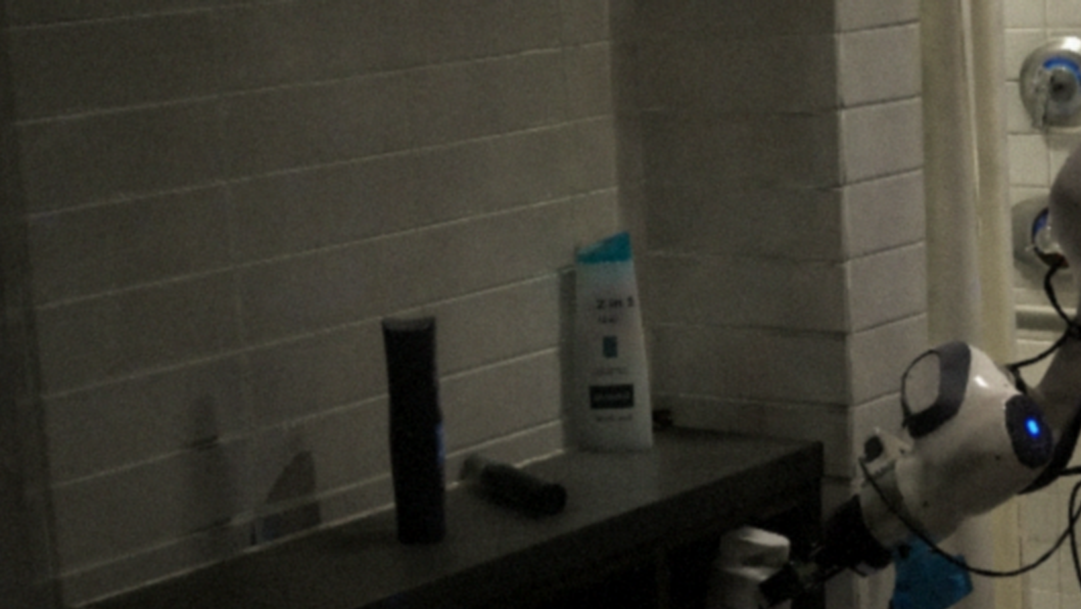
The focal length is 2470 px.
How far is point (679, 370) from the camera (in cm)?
258.1
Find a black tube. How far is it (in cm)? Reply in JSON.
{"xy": [493, 473], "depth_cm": 232.7}
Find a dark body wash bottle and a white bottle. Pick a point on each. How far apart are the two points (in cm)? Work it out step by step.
Dark body wash bottle: pixel (415, 479), depth ≈ 215.2 cm
White bottle: pixel (620, 352), depth ≈ 246.6 cm
Offset across the image ≈ 21.7 cm
Depth offset = 246.6 − 215.2 = 31.4 cm
Straight-line distance = √(offset across the image² + depth offset²) = √(21.7² + 31.4²) = 38.2 cm
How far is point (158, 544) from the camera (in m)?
2.104
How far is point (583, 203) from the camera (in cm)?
249.6
